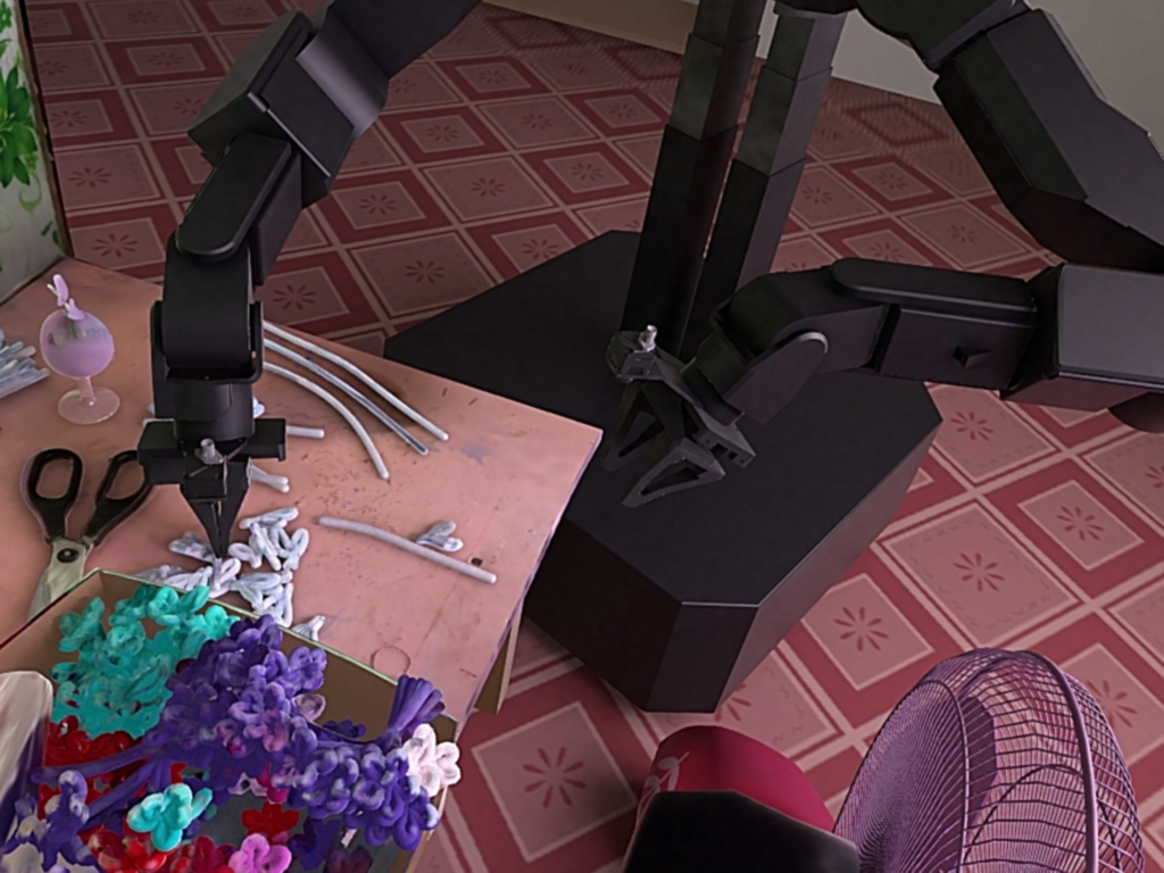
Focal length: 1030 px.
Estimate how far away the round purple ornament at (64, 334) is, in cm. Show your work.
Physical size ≈ 5.0 cm
Endpoints: (43, 354), (89, 313)
Apparent size = √((89 - 43)² + (354 - 313)²) = 62 px
Depth = focal length · physical size / apparent size = 1030 · 5.0 / 62 = 83.1 cm
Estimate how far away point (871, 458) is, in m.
1.34
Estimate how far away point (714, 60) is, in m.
1.10
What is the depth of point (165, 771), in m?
0.53
